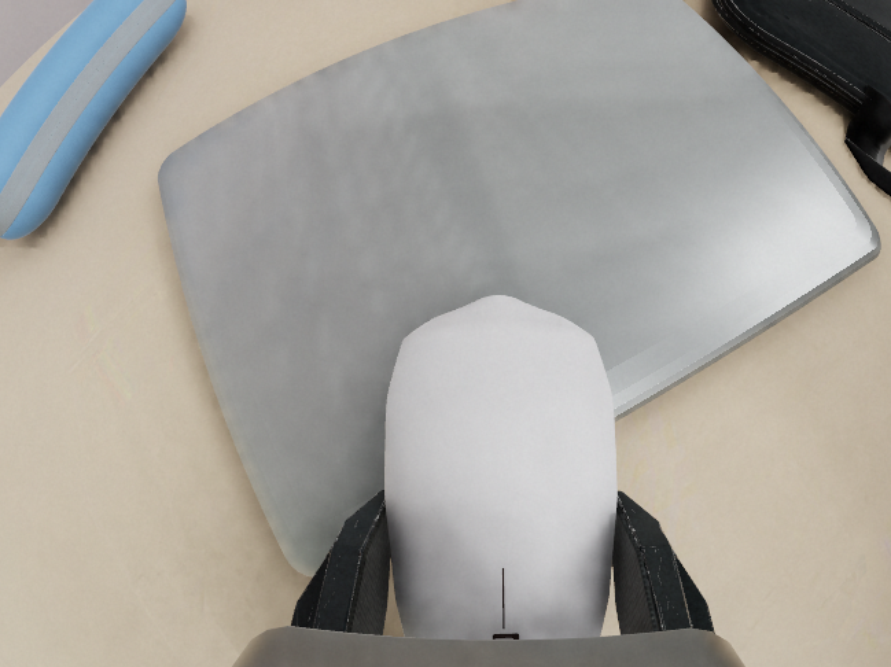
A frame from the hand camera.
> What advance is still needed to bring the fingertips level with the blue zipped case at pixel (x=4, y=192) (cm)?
10.3 centimetres in the pointing direction.
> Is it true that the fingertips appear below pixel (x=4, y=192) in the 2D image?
Yes.
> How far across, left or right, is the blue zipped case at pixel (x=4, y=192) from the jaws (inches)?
My estimate is 10.6 inches to the left.
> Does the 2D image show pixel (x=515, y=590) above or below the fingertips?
In the 2D image, pixel (x=515, y=590) is below the fingertips.
